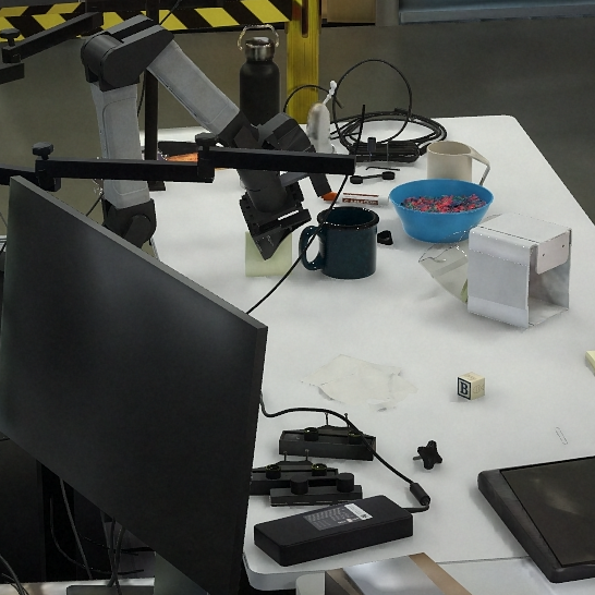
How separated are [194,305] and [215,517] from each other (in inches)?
9.30

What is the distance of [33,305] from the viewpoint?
10.787ft

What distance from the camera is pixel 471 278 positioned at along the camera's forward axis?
4266 mm

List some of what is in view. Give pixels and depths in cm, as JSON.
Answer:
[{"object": "black power adapter", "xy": [336, 538], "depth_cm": 350.2}, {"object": "screen", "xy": [131, 438], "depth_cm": 312.6}, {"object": "black laptop", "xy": [543, 512], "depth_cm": 356.1}, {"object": "marker", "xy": [381, 199], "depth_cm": 474.7}, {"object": "white box", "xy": [499, 284], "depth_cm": 423.2}]

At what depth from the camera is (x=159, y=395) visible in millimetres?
3055

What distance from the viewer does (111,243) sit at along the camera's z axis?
10.165 feet

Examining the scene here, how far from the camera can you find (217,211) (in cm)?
472.7

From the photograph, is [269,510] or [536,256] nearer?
[269,510]

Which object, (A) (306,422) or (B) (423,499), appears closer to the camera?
(B) (423,499)

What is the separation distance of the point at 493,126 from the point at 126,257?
219.3 centimetres

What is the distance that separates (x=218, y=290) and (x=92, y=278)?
123.6cm

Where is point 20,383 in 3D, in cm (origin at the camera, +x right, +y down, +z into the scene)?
(-34.3, 10.6, 334.8)

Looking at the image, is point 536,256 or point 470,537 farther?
point 536,256

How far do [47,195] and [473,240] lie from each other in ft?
3.819

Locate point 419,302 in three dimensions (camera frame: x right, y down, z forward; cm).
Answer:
(19.4, 0.8, 433.3)

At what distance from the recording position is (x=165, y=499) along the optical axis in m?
3.079

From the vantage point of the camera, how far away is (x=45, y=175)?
372.7 centimetres

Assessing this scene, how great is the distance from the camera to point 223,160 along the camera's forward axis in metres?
3.686
